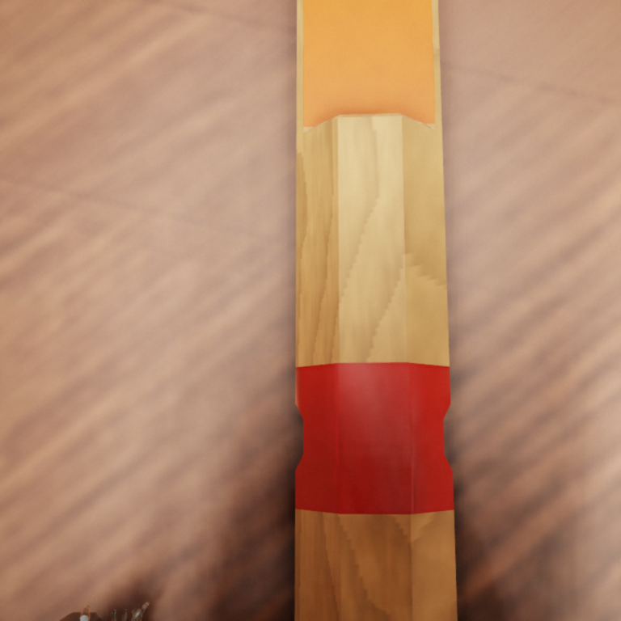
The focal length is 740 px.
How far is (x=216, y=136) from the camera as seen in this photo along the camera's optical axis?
0.388ft

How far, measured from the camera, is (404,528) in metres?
0.09

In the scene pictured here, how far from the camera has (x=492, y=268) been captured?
11.2 centimetres

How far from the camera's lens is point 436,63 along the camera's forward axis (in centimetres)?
10.2

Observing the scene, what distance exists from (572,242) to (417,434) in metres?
0.04

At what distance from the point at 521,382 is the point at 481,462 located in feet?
0.04

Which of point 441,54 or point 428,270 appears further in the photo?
point 441,54

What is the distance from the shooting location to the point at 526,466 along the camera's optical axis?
0.11 m

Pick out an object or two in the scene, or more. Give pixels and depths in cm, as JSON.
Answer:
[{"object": "log", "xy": [352, 70], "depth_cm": 10.2}]

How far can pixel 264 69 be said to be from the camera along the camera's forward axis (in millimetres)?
120

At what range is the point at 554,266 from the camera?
0.366 ft

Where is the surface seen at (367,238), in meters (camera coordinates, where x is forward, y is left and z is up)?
(0.093, -0.007, 0.009)

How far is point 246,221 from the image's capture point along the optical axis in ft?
0.38

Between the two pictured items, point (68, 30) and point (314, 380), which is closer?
point (314, 380)

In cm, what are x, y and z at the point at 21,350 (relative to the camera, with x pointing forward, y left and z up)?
(11.4, 4.5, -0.6)

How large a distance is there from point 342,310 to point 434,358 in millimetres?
13

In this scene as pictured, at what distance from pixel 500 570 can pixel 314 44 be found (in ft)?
0.26

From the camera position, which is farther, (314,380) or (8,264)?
(8,264)
